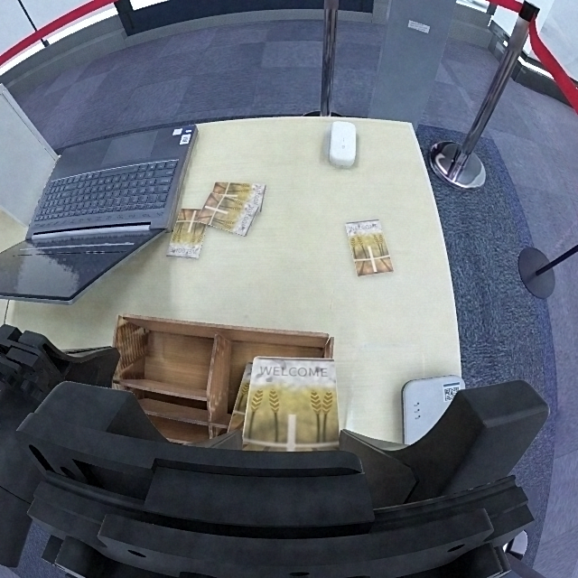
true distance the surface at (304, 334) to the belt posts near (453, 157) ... 161 centimetres
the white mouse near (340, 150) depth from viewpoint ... 44 centimetres
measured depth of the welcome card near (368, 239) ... 41 centimetres
